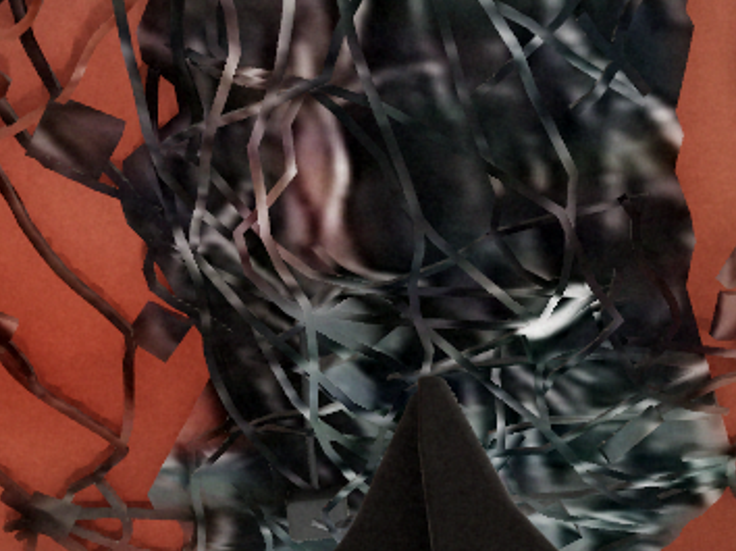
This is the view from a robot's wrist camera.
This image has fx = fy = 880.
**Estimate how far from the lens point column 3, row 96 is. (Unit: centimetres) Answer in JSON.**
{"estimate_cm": 11.8}

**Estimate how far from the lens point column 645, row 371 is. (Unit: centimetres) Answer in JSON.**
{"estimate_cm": 15.2}

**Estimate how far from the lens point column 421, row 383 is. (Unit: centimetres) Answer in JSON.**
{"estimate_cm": 10.7}

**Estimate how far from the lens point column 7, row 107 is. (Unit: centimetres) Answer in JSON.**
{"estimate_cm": 11.9}

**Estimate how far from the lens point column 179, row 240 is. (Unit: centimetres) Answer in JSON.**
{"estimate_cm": 12.9}

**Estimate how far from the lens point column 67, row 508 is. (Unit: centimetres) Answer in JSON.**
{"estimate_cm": 16.3}

